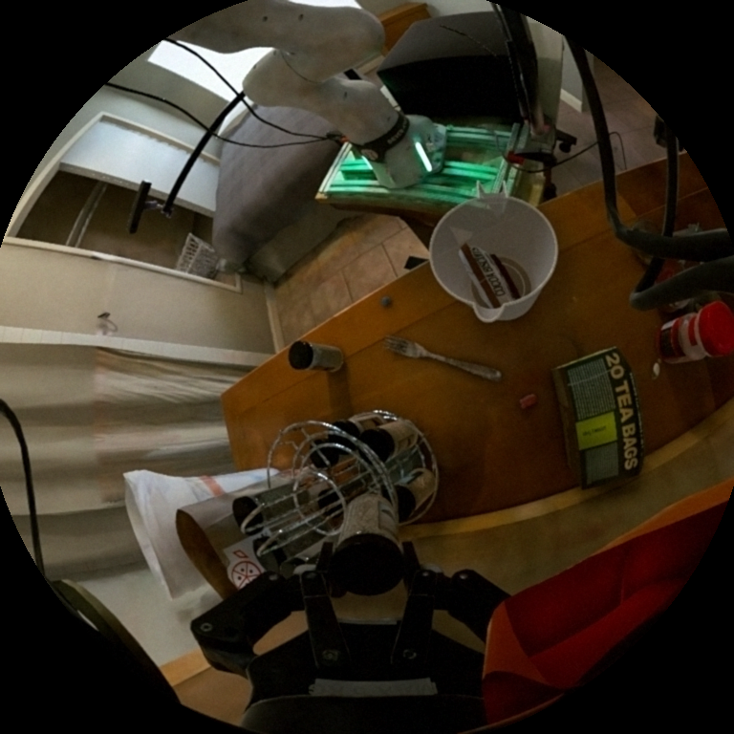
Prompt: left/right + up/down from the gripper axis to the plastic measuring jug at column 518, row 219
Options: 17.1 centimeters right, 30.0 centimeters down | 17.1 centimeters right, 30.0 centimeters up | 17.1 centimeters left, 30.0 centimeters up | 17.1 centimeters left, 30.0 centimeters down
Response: 17.1 centimeters right, 30.0 centimeters up

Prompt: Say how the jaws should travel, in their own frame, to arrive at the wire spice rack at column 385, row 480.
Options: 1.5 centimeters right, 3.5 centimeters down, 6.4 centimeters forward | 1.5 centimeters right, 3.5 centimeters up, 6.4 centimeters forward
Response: 1.5 centimeters right, 3.5 centimeters up, 6.4 centimeters forward

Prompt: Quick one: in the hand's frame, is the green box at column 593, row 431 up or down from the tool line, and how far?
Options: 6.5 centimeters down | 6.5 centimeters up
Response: 6.5 centimeters up

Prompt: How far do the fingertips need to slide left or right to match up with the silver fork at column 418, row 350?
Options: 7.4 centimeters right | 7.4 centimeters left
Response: 7.4 centimeters right

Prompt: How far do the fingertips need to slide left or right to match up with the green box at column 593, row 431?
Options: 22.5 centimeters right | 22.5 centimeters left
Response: 22.5 centimeters right

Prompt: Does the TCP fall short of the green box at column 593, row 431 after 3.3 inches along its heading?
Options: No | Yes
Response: No

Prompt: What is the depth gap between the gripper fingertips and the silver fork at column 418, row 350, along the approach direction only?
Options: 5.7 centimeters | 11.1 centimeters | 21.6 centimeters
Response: 21.6 centimeters

